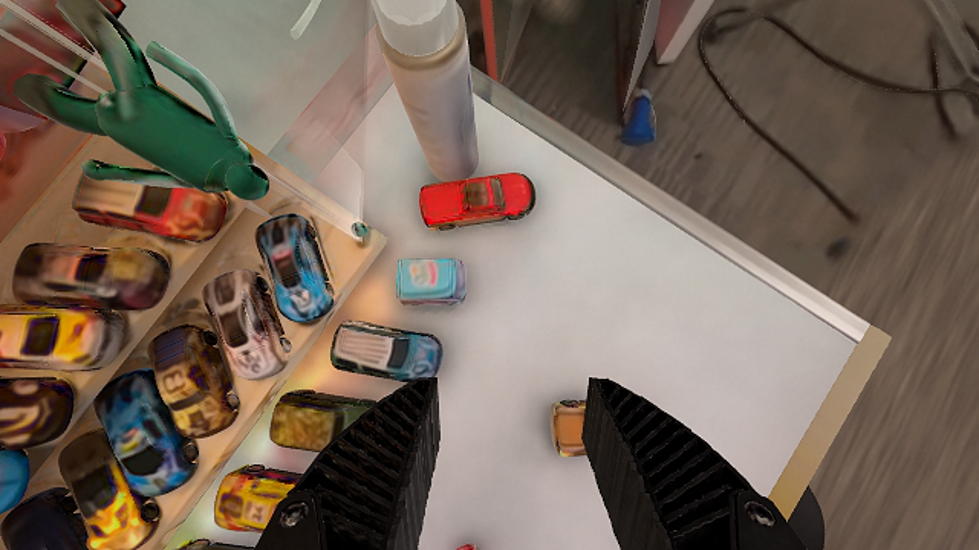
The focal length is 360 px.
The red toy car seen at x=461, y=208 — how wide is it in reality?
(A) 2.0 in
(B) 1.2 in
(B)
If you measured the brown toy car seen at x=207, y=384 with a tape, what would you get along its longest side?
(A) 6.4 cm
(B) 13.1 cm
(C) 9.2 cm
(A)
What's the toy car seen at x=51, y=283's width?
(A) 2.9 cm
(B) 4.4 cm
(A)
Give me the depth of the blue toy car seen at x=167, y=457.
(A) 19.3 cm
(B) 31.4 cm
(A)
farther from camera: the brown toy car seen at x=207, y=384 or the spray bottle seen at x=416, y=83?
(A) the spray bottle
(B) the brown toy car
(B)
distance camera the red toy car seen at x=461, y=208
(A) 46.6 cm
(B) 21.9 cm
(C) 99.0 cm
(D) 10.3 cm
(B)
